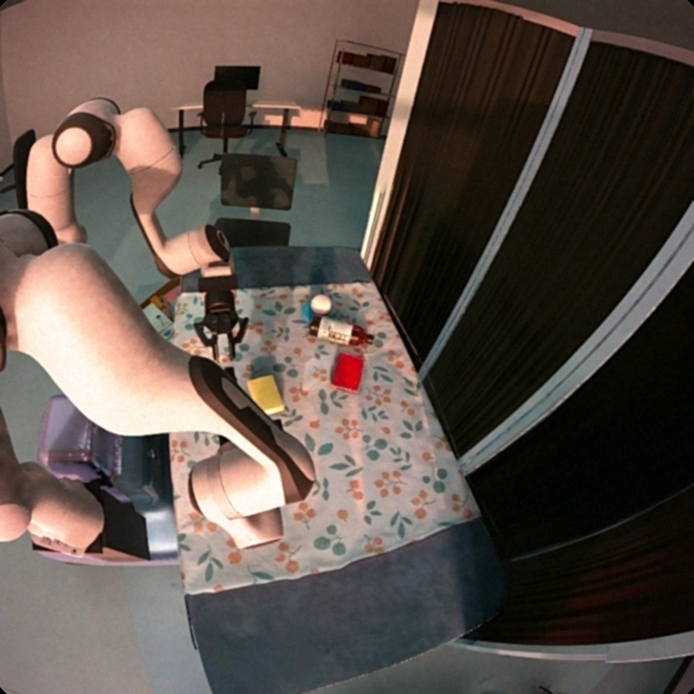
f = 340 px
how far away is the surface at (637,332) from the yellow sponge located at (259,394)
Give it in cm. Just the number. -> 82.3
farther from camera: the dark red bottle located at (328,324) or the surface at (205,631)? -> dark red bottle located at (328,324)
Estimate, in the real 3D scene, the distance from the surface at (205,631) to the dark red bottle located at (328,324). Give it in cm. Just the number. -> 84.5
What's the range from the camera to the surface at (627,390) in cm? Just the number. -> 46.3
